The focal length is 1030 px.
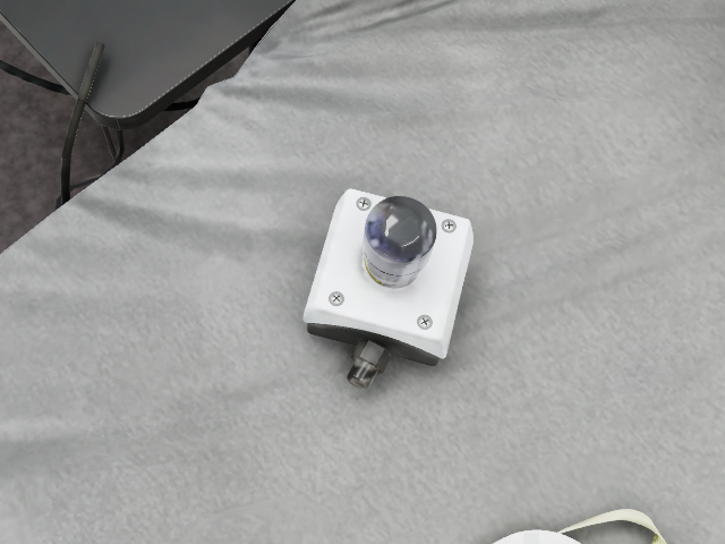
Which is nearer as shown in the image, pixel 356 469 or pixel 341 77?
pixel 356 469

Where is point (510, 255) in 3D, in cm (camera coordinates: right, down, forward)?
(8.9, -1.0, 62.0)

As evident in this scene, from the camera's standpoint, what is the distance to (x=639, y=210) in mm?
636

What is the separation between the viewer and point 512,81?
0.67 metres

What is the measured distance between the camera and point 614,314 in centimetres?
61.1

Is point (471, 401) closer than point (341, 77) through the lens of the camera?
Yes

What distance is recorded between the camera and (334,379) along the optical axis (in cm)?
58.7

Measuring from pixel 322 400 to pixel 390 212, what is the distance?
0.13m

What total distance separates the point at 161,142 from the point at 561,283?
0.26 meters

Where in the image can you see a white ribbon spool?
(638, 518)

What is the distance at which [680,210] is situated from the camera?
2.095 feet

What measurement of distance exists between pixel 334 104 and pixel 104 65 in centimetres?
14.7

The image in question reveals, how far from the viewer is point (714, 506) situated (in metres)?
0.57

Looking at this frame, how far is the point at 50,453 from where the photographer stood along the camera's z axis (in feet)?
1.85

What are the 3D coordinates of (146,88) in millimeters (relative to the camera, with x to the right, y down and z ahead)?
(-135, -114, 646)

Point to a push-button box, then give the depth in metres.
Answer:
[400,255], 0.505 metres

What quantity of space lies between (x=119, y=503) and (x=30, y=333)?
0.365ft

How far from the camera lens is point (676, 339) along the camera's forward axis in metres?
0.61

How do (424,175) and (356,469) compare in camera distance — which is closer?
(356,469)
